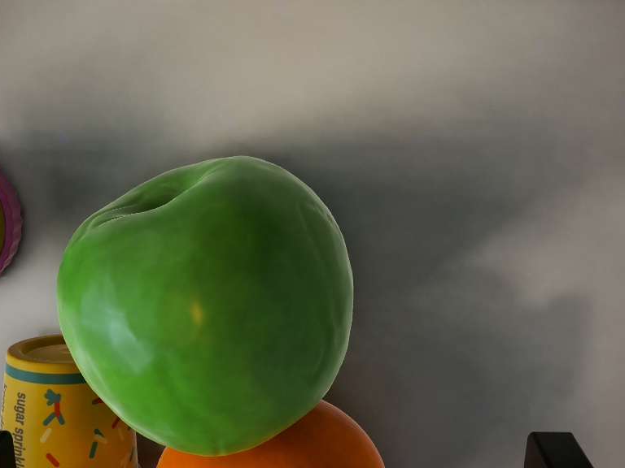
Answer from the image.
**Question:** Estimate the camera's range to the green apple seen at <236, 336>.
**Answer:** 5.6 inches

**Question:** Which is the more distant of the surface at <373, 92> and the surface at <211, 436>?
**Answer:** The surface at <373, 92>

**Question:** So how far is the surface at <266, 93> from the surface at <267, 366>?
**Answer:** 3.7 inches

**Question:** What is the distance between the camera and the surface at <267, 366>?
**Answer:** 5.8 inches

